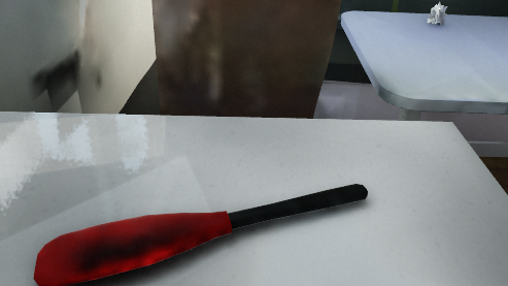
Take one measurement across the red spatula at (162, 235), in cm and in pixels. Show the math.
Actual size ~ 22.1 cm
Opposite edges: (35, 267), (363, 185)
Size in the image = sqrt((363 - 35)**2 + (267 - 185)**2) = 338 px
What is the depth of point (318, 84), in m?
0.563
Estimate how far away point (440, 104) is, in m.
0.930
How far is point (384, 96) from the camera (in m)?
0.957
